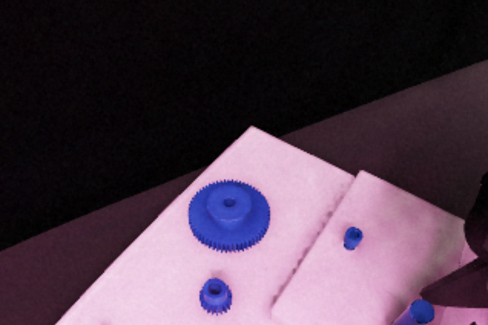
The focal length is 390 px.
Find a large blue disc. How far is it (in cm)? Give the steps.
Pixel: (235, 229)
Opposite edges: (187, 216), (270, 216)
Apparent size = 270 - 187 = 83 px
Physical size ~ 6.1 cm
Depth = focal length * physical size / apparent size = 390 * 6.1 / 83 = 28.7 cm
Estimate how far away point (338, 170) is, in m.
0.35
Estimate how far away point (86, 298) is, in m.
0.23
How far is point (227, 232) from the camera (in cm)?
27.3
